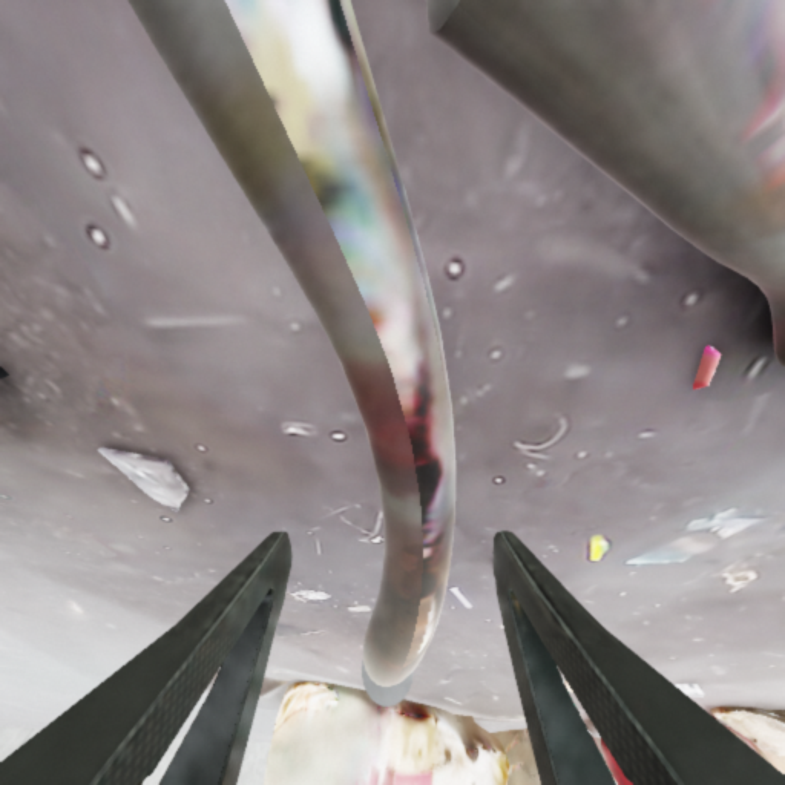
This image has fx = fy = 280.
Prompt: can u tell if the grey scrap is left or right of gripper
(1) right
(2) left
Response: (2) left

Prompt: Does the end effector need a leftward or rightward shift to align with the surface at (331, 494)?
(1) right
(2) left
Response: (2) left

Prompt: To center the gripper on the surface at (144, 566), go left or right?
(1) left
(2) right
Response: (1) left

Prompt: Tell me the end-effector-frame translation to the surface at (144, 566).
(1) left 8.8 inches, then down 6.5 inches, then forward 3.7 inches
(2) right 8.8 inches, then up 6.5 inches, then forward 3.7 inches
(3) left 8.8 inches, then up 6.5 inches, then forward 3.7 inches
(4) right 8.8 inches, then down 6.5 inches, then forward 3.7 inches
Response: (1) left 8.8 inches, then down 6.5 inches, then forward 3.7 inches

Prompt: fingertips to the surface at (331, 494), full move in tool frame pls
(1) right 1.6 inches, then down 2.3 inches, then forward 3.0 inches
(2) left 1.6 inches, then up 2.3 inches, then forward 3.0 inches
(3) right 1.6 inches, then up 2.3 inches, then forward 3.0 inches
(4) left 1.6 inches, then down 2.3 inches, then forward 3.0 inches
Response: (4) left 1.6 inches, then down 2.3 inches, then forward 3.0 inches

